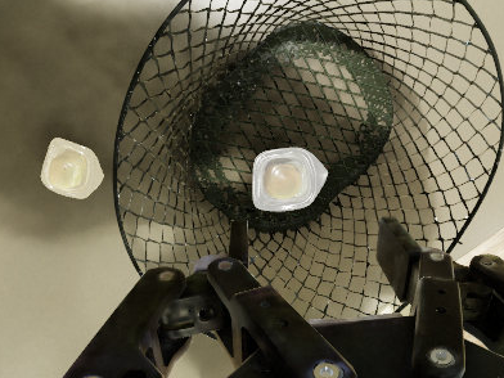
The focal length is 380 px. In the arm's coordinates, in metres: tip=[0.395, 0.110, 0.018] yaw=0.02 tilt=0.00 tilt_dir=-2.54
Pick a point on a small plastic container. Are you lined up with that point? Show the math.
Small plastic container: pixel (298, 187)
Spot straight below the gripper: (295, 188)
Gap right in the image: about 0.002 m
Gap up in the image: about 0.000 m
Image right, in the arm's axes = (cos(yaw), sin(yaw)) = (cos(0.02), sin(0.02)) = (1.000, 0.020)
Image up, in the arm's axes = (-sin(yaw), cos(yaw)) = (-0.020, 1.000)
Move = gap right * image right + gap up * image up = 0.002 * (1.000, 0.020) + 0.000 * (-0.020, 1.000) = (0.002, 0.000) m
Target = tip + move = (0.395, 0.110) + (0.002, 0.000) = (0.397, 0.110) m
Length of the move = sqrt(0.002^2 + 0.000^2) = 0.002 m
Lined up (within 0.02 m)? 0.002 < 0.02, so yes
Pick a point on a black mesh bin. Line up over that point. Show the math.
Black mesh bin: pixel (284, 48)
Spot straight below the gripper: (295, 188)
Gap right in the image: about -0.003 m
Gap up in the image: about 0.086 m
Image right, in the arm's axes = (cos(yaw), sin(yaw)) = (cos(0.02), sin(0.02)) = (1.000, 0.020)
Image up, in the arm's axes = (-sin(yaw), cos(yaw)) = (-0.020, 1.000)
Move = gap right * image right + gap up * image up = -0.003 * (1.000, 0.020) + 0.086 * (-0.020, 1.000) = (-0.005, 0.086) m
Target = tip + move = (0.395, 0.110) + (-0.005, 0.086) = (0.390, 0.196) m
Length of the move = sqrt((-0.005)^2 + 0.086^2) = 0.086 m
Lined up to begin with (within 0.02 m)? 0.086 >= 0.02, so no
